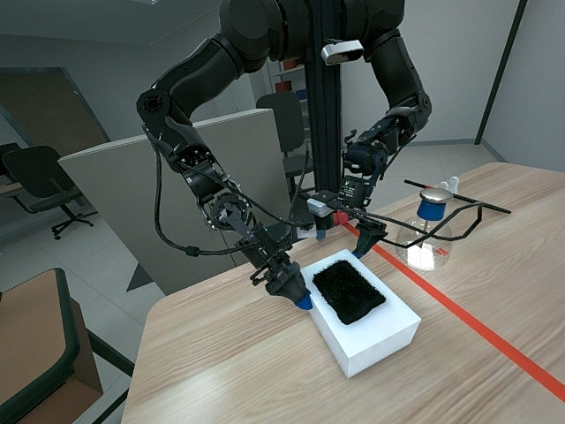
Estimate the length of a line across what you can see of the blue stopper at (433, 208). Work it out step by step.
True size ≈ 5.9 cm
Opposite edges: (432, 220), (437, 188)
Size in pixels = √((437 − 432)² + (220 − 188)²) = 32 px
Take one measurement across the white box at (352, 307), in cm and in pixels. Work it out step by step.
True size ≈ 12.7 cm
Opposite edges: (318, 327), (388, 287)
Size in pixels = √((388 − 318)² + (327 − 287)²) = 81 px
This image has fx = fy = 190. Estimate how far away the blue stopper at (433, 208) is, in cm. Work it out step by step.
Depth = focal length × true size ÷ size in pixels = 190 × 5.9 ÷ 32 = 35.0 cm
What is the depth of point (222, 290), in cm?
44.8
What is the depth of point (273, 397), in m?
0.273
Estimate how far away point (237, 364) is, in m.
0.316
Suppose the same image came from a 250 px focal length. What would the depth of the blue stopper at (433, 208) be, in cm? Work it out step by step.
Depth = focal length × true size ÷ size in pixels = 250 × 5.9 ÷ 32 = 46.1 cm
